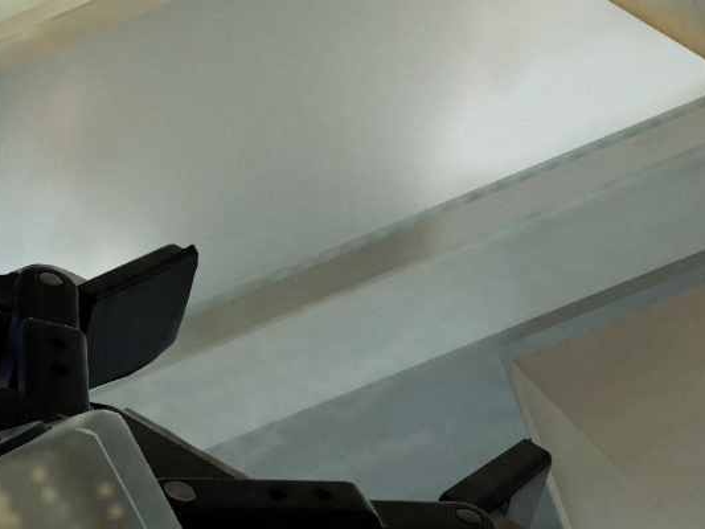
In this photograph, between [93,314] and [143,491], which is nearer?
[143,491]

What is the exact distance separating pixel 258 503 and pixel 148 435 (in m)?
0.031

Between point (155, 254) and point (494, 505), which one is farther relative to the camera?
point (155, 254)

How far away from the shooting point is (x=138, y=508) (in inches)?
15.20

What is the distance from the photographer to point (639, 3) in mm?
679

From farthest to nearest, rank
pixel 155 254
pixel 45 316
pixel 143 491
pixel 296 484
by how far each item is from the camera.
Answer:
pixel 155 254 > pixel 45 316 > pixel 296 484 > pixel 143 491

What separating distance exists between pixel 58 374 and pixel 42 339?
0.46 inches

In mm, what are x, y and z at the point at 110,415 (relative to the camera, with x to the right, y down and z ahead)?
(-32, 20, 392)

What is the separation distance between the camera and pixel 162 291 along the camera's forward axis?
589 mm

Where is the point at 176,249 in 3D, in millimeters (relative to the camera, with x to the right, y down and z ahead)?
(-35, -3, 594)

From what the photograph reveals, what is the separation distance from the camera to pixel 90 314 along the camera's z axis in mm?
567

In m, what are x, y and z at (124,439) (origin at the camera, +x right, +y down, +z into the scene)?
(-0.030, 0.023, 0.390)

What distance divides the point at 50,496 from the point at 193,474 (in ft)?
0.459

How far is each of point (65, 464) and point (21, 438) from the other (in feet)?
0.043

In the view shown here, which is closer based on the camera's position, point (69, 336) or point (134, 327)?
point (69, 336)

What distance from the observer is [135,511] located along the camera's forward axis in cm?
38.6

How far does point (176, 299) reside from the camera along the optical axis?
596 mm

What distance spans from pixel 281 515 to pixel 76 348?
0.055 meters

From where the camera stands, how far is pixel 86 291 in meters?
0.568

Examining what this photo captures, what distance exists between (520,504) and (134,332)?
8.5 centimetres

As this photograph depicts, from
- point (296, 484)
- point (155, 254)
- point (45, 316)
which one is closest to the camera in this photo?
point (296, 484)

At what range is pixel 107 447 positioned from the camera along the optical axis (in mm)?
386

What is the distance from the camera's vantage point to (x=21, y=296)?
0.554 meters
